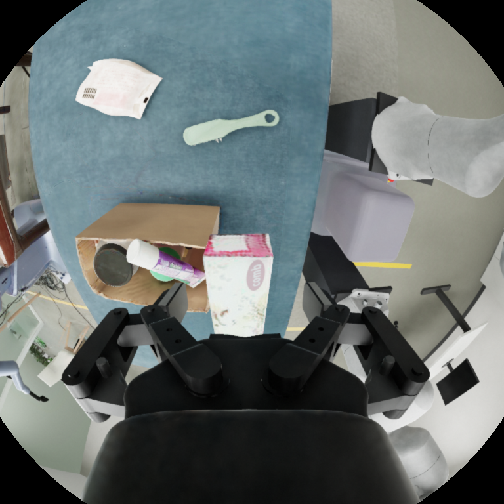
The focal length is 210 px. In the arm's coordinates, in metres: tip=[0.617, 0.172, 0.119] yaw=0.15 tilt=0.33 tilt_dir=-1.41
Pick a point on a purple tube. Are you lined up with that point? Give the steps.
Purple tube: pixel (193, 278)
Where the gripper would land: (244, 267)
Offset right in the picture: about -0.088 m
Offset up in the picture: about -0.117 m
Picture right, in the arm's axes = (cos(yaw), sin(yaw)) = (cos(0.15), sin(0.15)) = (0.989, 0.149)
Picture up, in the arm's axes = (-sin(yaw), cos(yaw)) = (-0.149, 0.989)
Move = offset right * picture right + offset up * picture up = -0.088 * (0.989, 0.149) + (-0.117) * (-0.149, 0.989) = (-0.070, -0.129) m
New position = tip + move = (0.617, 0.172) + (-0.070, -0.129) = (0.547, 0.043) m
Length of the move = sqrt((-0.070)^2 + (-0.129)^2) = 0.147 m
Lined up (within 0.02 m)? 0.147 >= 0.02, so no
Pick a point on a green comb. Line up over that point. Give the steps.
Green comb: pixel (202, 132)
Where the gripper would land: (244, 267)
Offset right in the picture: about -0.071 m
Offset up in the picture: about 0.111 m
Picture right, in the arm's axes = (cos(yaw), sin(yaw)) = (cos(0.15), sin(0.15)) = (0.989, 0.149)
Picture up, in the arm's axes = (-sin(yaw), cos(yaw)) = (-0.149, 0.989)
Move = offset right * picture right + offset up * picture up = -0.071 * (0.989, 0.149) + 0.111 * (-0.149, 0.989) = (-0.087, 0.099) m
New position = tip + move = (0.617, 0.172) + (-0.087, 0.099) = (0.530, 0.271) m
Length of the move = sqrt((-0.087)^2 + 0.099^2) = 0.132 m
Lined up before moving (within 0.02 m)? 0.132 >= 0.02, so no
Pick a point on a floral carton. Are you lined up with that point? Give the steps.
Floral carton: pixel (231, 287)
Where the gripper would land: (244, 267)
Offset right in the picture: about -0.013 m
Offset up in the picture: about -0.023 m
Picture right, in the arm's axes = (cos(yaw), sin(yaw)) = (cos(0.15), sin(0.15)) = (0.989, 0.149)
Picture up, in the arm's axes = (-sin(yaw), cos(yaw)) = (-0.149, 0.989)
Move = offset right * picture right + offset up * picture up = -0.013 * (0.989, 0.149) + (-0.023) * (-0.149, 0.989) = (-0.009, -0.025) m
New position = tip + move = (0.617, 0.172) + (-0.009, -0.025) = (0.608, 0.147) m
Length of the move = sqrt((-0.009)^2 + (-0.025)^2) = 0.027 m
Lined up (within 0.02 m)? 0.027 >= 0.02, so no
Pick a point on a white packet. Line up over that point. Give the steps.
White packet: pixel (102, 86)
Where the gripper would land: (244, 267)
Offset right in the picture: about -0.256 m
Offset up in the picture: about 0.234 m
Picture right, in the arm's axes = (cos(yaw), sin(yaw)) = (cos(0.15), sin(0.15)) = (0.989, 0.149)
Picture up, in the arm's axes = (-sin(yaw), cos(yaw)) = (-0.149, 0.989)
Move = offset right * picture right + offset up * picture up = -0.256 * (0.989, 0.149) + 0.234 * (-0.149, 0.989) = (-0.288, 0.193) m
New position = tip + move = (0.617, 0.172) + (-0.288, 0.193) = (0.329, 0.365) m
Length of the move = sqrt((-0.288)^2 + 0.193^2) = 0.347 m
Lined up before moving (within 0.02 m)? 0.347 >= 0.02, so no
